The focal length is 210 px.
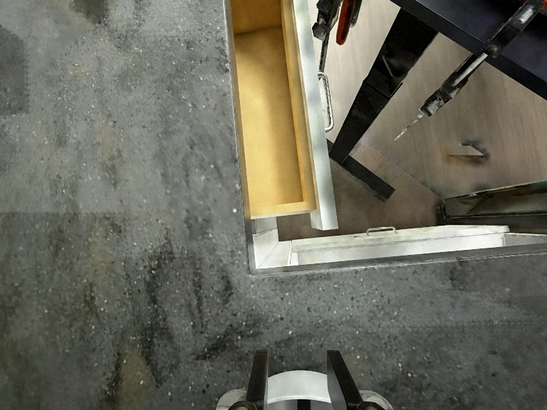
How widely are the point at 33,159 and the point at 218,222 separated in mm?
235

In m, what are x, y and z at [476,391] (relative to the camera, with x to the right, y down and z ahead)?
(0.189, 0.172, 0.191)

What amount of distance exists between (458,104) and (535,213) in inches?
28.42

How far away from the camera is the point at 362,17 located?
1.132 meters

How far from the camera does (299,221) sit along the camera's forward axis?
3.528ft

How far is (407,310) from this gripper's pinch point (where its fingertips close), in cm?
14.4

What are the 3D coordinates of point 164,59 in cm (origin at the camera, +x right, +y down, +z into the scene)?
(-12.7, -17.0, 25.2)

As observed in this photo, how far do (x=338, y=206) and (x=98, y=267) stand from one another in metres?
0.977

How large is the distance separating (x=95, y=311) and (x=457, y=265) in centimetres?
37.6

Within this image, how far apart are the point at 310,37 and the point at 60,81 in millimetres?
316

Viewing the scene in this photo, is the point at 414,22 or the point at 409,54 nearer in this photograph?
the point at 414,22

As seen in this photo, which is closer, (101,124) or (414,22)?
(101,124)

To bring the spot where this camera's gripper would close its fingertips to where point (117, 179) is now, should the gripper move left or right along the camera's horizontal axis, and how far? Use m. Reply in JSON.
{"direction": "left", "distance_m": 0.188}

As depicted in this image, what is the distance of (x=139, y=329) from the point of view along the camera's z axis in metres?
0.228

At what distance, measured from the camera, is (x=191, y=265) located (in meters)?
0.228

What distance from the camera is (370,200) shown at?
1049 millimetres

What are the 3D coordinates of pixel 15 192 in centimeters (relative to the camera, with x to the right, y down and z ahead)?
(-29.9, -1.4, 25.6)

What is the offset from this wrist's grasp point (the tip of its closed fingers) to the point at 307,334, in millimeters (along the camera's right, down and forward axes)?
(21, 38, 90)

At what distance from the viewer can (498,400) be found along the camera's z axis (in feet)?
0.619

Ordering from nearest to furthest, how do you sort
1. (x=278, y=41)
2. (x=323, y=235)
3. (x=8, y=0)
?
(x=8, y=0)
(x=278, y=41)
(x=323, y=235)

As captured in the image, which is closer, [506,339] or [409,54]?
[506,339]

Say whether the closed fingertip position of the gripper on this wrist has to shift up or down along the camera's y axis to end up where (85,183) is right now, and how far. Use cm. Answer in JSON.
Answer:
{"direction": "up", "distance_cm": 11.6}

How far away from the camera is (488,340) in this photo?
19.4cm

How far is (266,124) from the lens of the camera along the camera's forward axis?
0.405 m

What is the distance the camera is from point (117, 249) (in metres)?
0.238

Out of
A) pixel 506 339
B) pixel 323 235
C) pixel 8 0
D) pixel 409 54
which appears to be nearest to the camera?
pixel 506 339

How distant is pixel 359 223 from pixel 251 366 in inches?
37.39
